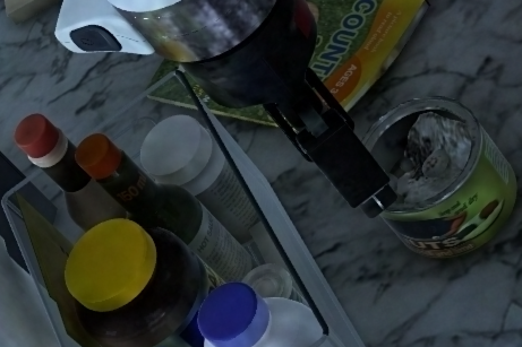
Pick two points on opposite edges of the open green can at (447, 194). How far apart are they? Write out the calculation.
Real span ~ 10.3 cm
Opposite edges: (388, 110), (483, 244)
Apparent span = sqrt((483 - 388)**2 + (244 - 110)**2) = 164 px
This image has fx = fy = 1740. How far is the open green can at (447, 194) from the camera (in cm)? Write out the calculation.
Distance from the camera = focal length * real span / apparent span = 1740 * 10.3 / 164 = 109.3 cm
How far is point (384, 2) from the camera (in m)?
1.225
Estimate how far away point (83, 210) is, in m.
1.117
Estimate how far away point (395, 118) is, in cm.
109.7
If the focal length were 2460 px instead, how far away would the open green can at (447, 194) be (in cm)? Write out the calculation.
Distance from the camera = focal length * real span / apparent span = 2460 * 10.3 / 164 = 154.5 cm
